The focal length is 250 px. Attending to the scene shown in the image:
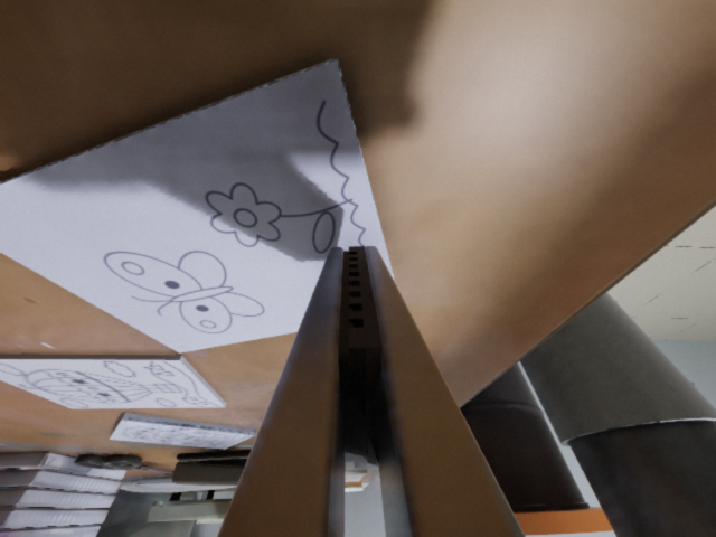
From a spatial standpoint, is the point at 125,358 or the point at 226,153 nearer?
the point at 226,153

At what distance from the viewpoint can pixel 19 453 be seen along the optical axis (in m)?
0.32

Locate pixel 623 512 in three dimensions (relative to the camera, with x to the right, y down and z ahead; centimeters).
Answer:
(30.7, 28.2, 28.8)

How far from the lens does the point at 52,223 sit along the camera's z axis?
7.4 centimetres

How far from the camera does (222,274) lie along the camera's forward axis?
9.2cm

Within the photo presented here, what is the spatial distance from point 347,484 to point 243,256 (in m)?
1.02

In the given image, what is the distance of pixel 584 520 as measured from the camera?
624 millimetres

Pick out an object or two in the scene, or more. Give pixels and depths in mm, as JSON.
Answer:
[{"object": "white card", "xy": [237, 173], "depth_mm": 65}]

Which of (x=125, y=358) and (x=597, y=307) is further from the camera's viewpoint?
(x=597, y=307)

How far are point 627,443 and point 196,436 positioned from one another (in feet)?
1.64

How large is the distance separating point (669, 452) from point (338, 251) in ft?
1.51

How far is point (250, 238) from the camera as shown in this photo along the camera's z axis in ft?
0.26

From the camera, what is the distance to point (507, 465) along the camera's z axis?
78.2 centimetres

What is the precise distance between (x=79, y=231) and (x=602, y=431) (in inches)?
20.27

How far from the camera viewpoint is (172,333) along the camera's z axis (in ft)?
0.39

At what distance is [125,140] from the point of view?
0.191ft

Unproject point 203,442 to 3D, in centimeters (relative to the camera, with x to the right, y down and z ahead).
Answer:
(-18.2, 20.4, 29.3)

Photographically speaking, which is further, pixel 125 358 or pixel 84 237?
pixel 125 358
